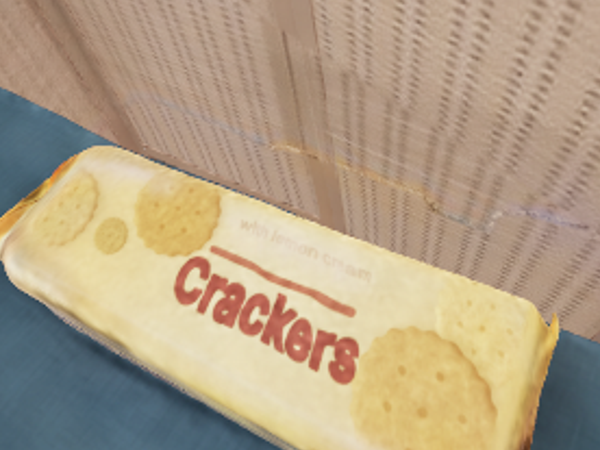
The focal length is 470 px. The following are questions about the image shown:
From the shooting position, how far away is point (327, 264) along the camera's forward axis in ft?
0.452

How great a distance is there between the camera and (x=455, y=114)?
516 mm

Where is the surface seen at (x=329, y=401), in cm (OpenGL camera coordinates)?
(0.7, -4.4, -11.6)

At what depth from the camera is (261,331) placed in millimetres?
128

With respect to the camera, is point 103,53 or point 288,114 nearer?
point 288,114

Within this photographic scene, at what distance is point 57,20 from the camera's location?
877 millimetres

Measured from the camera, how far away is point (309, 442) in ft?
0.371

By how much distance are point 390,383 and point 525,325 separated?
0.135 ft

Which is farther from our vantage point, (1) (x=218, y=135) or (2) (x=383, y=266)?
(1) (x=218, y=135)

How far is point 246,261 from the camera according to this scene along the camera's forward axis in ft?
0.463

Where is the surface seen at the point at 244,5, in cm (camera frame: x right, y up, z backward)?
(-6.9, 27.9, -62.4)

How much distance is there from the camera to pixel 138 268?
0.473ft

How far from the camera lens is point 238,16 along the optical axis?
646 millimetres

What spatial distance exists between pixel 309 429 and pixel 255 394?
0.016m

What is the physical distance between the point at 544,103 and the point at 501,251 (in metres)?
0.249

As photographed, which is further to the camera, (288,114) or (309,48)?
(288,114)

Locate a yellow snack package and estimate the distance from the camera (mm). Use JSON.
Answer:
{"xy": [135, 244], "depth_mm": 149}

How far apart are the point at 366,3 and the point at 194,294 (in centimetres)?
44.9
